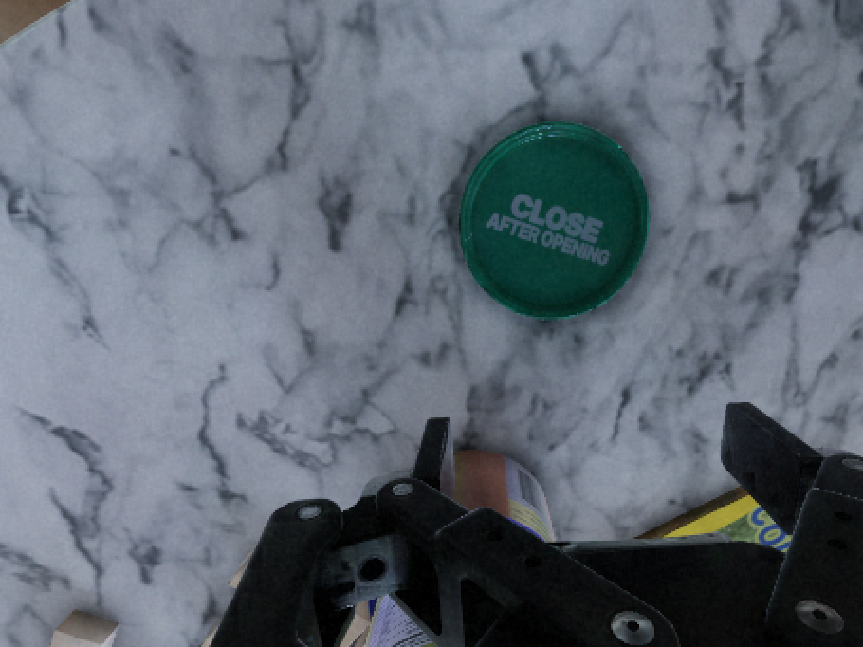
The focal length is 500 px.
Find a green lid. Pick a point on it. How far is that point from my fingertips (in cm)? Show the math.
Where the fingertips would meet: at (580, 420), depth ≈ 16.7 cm
Green lid: at (518, 251), depth ≈ 23.0 cm
Forward = object depth - fingertip depth = 23.0 - 16.7 = 6.3 cm
Right of the fingertips ≈ -1.8 cm
Down from the fingertips ≈ -7.0 cm
Straight-line distance = sqrt(forward^2 + right^2 + down^2) = sqrt(6.3^2 + (-1.8)^2 + (-7.0)^2) = 9.6 cm
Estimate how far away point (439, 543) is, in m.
0.088
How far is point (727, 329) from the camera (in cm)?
25.0
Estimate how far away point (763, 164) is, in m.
0.227
